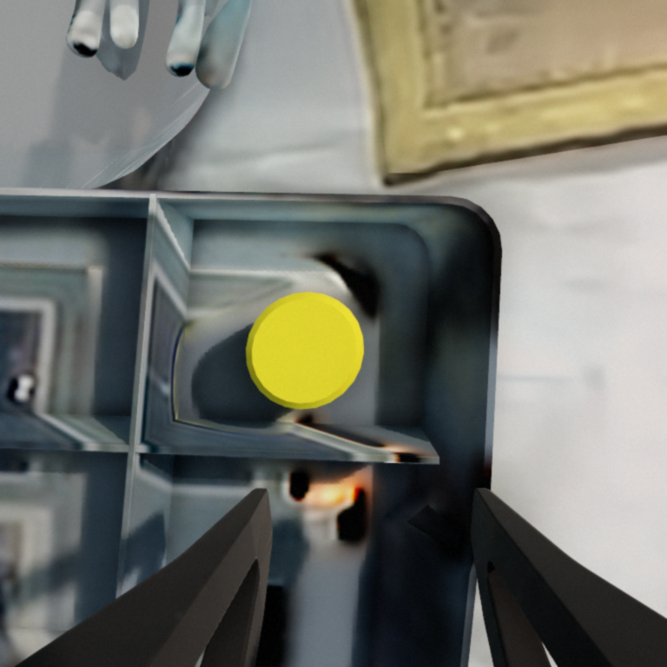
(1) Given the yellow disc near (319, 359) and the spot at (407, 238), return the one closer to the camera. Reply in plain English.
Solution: The yellow disc near (319, 359), it seems.
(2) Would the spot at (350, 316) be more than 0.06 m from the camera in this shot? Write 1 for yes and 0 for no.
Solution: 1
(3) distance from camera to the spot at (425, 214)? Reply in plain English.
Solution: It's 0.149 m away.
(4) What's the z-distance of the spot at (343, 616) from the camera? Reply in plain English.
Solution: Depth: 0.167 m.
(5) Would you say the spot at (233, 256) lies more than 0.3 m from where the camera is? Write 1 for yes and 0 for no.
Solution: 0
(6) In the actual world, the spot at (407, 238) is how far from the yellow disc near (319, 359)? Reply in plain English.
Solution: ~0.057 m
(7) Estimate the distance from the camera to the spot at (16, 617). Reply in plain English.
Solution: That's 0.170 m.
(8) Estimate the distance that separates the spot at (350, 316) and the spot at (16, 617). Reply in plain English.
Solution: They're about 0.151 m apart.
